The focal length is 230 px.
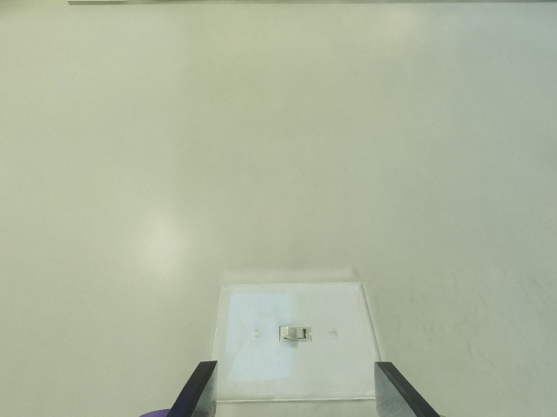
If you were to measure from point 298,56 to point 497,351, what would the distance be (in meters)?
0.575

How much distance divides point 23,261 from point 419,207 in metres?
0.412

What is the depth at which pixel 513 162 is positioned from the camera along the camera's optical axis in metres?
0.301

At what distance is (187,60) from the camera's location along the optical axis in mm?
502

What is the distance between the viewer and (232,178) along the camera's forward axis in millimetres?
286

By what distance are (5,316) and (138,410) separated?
0.146 m

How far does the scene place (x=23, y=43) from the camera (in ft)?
1.871

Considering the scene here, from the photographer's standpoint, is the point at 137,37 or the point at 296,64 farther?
the point at 137,37

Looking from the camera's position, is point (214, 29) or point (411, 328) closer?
point (411, 328)

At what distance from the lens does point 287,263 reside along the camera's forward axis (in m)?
0.218

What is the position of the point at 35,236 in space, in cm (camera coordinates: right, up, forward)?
(-25.3, -2.9, 23.7)

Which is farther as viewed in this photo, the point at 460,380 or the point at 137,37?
the point at 137,37

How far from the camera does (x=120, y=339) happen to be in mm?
181

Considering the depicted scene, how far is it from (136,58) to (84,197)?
16.24 inches

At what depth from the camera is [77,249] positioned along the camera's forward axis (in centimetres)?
22.8

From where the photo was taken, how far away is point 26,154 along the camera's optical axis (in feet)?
1.037

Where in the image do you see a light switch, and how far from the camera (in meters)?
(293, 331), 0.174 meters

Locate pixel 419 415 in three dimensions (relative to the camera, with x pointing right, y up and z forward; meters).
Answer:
(0.042, -0.063, 0.069)
